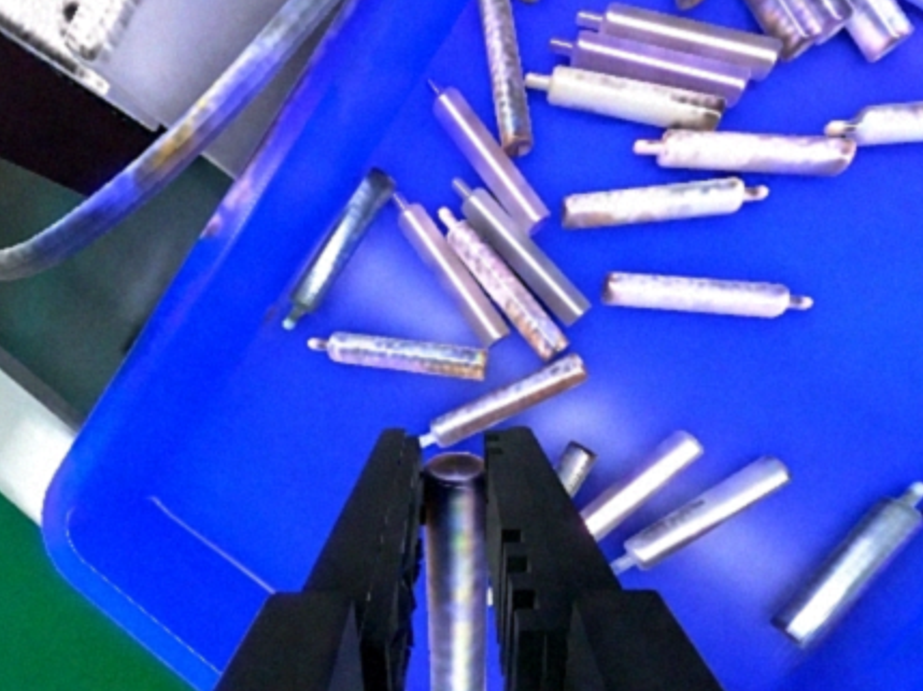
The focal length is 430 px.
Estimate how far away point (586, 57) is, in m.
0.142
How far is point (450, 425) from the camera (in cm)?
14.7
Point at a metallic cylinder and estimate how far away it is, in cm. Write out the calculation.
Pixel: (448, 550)
Edges: (428, 600), (488, 598)
Apparent span = √((488 - 428)² + (600 - 598)²) = 60 px
Actual span ≈ 1.0 cm
Distance from the camera = focal length · actual span / apparent span = 430 · 1.0 / 60 = 7.2 cm
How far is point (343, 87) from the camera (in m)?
0.137
